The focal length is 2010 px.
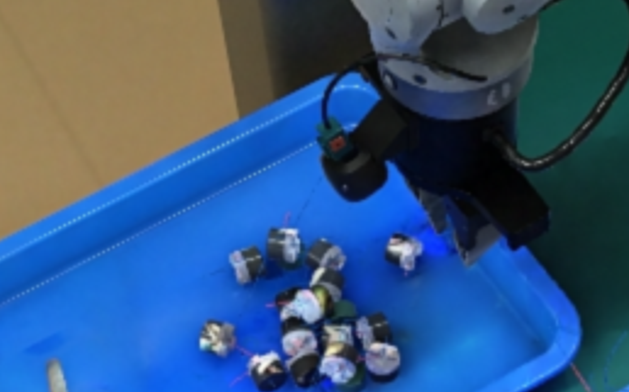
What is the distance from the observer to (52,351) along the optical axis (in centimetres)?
121.8

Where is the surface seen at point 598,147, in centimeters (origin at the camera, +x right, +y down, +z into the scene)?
(18.1, -3.2, 128.1)

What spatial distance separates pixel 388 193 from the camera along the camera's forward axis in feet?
4.162

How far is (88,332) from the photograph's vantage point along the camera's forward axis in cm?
122.4

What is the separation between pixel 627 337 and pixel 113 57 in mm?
1253

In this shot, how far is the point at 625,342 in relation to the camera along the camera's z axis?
1.193 metres

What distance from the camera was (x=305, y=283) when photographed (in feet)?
3.927

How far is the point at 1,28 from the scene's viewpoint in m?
2.390

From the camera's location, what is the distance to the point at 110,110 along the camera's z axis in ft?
7.558

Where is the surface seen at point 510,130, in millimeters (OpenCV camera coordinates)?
(99, -34, 1019)

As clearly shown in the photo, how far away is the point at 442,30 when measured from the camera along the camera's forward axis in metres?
0.965

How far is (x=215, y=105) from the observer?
2.296 m

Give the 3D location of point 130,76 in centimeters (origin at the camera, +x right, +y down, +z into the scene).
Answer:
(-20.9, -13.6, 233.1)

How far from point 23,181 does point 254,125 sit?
3.353ft

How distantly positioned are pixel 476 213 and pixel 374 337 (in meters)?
0.173

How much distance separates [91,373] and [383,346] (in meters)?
0.175
